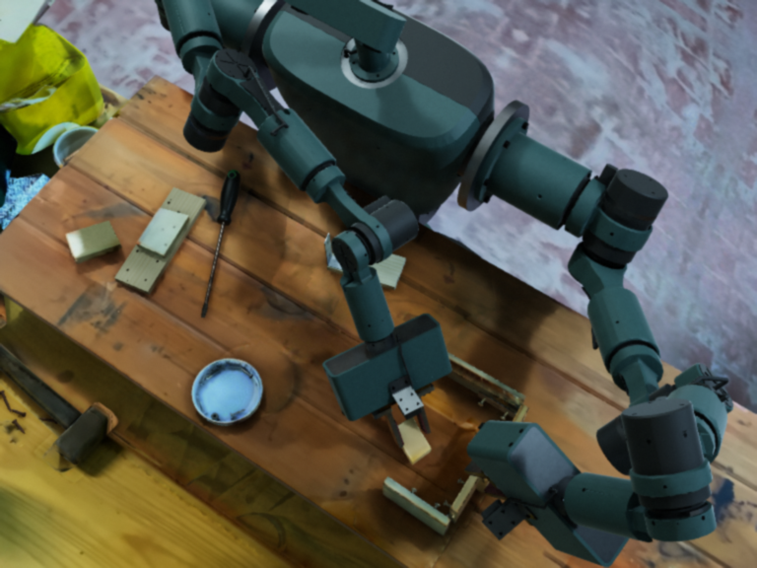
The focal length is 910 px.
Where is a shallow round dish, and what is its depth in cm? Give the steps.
Location: (241, 390)
Opposite edges: (192, 391), (261, 391)
Apparent size = 261 - 192 = 69 px
True size: about 9.7 cm
Depth = focal length * true size / apparent size = 910 * 9.7 / 69 = 127.9 cm
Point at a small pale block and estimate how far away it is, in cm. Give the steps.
Location: (414, 447)
Opposite edges: (401, 423), (421, 457)
Apparent size = sqrt((421 - 401)^2 + (457 - 423)^2) = 39 px
True size: about 5.4 cm
Depth = focal length * true size / apparent size = 910 * 5.4 / 39 = 126.0 cm
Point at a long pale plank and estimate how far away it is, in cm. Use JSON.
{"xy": [148, 274], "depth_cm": 136.3}
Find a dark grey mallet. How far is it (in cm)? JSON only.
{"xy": [82, 439], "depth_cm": 135.9}
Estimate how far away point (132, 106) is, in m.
1.523
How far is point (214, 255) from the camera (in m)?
1.391
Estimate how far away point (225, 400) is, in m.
1.280
